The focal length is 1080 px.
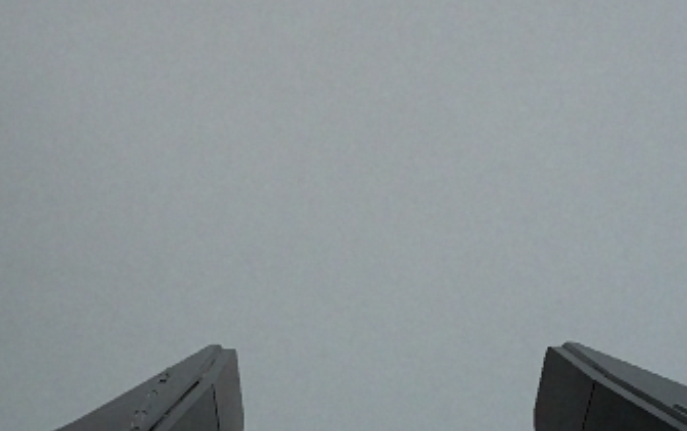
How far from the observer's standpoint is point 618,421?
0.078m

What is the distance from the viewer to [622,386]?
0.264 feet

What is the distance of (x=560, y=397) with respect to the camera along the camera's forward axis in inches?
3.81

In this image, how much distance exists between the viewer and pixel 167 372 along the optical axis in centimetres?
8.4

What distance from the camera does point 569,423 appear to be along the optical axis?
93 millimetres

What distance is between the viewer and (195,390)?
81 millimetres

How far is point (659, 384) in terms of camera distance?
0.079 meters

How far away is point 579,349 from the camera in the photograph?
0.318 ft
